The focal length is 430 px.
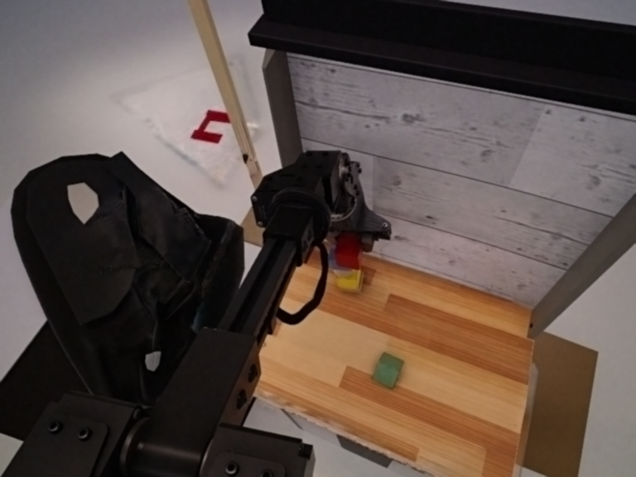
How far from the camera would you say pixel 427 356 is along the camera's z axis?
564 millimetres

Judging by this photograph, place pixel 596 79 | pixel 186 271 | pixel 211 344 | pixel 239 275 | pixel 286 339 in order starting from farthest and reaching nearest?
pixel 239 275, pixel 186 271, pixel 286 339, pixel 596 79, pixel 211 344

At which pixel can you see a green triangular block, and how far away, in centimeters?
(385, 372), 54.5 centimeters

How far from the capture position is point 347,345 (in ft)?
1.910

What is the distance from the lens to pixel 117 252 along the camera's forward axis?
2.276 feet

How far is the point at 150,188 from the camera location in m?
0.759

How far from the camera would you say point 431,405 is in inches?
20.96

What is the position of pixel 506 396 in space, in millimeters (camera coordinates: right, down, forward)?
(234, 196, 529)

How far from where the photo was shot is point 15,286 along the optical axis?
74.4cm

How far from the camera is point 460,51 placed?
31.8 cm

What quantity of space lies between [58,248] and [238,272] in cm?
36.7

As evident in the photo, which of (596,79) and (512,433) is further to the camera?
(512,433)

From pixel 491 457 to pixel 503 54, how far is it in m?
0.438

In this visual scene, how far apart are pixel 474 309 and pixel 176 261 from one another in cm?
44.8

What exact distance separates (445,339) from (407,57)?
0.385 m

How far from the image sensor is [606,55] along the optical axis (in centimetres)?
28.0

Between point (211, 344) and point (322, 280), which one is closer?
point (211, 344)

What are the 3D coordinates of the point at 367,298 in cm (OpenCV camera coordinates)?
(7.1, 8.7, 61.5)
